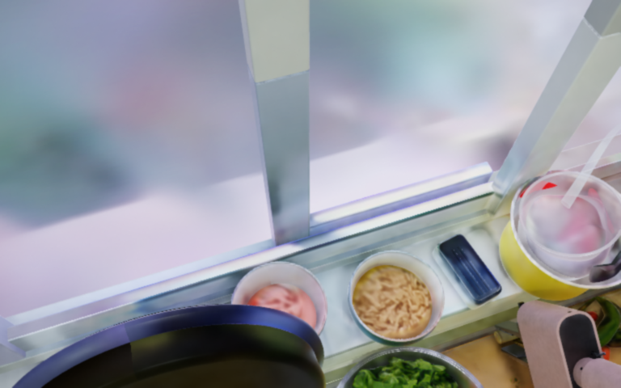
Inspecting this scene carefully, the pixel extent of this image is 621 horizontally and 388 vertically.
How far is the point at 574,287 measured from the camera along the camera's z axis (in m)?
0.688

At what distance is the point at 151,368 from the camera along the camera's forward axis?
448 millimetres

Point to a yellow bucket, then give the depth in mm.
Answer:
[580,211], 706 mm

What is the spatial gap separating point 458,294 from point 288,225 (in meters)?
0.280

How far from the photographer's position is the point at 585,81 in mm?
571

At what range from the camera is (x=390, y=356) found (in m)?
0.786

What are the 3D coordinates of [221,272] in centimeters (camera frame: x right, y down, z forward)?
(-12.2, 10.8, 72.4)

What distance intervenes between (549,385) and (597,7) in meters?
0.468

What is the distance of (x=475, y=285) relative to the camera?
756mm

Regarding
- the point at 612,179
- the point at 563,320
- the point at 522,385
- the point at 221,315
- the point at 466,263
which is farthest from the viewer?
the point at 612,179

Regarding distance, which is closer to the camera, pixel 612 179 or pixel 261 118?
pixel 261 118

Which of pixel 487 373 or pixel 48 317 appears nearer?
pixel 48 317

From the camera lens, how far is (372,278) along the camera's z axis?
29.32 inches

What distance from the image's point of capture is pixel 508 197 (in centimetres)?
77.6

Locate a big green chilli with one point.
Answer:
(607, 322)

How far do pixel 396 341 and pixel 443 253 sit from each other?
0.175m

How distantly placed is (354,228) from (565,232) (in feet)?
0.914

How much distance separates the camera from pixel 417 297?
0.730 m

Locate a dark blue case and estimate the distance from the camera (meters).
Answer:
[483,288], 0.754 meters

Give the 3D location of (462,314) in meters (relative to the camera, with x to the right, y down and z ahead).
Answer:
(0.225, 0.178, 0.786)
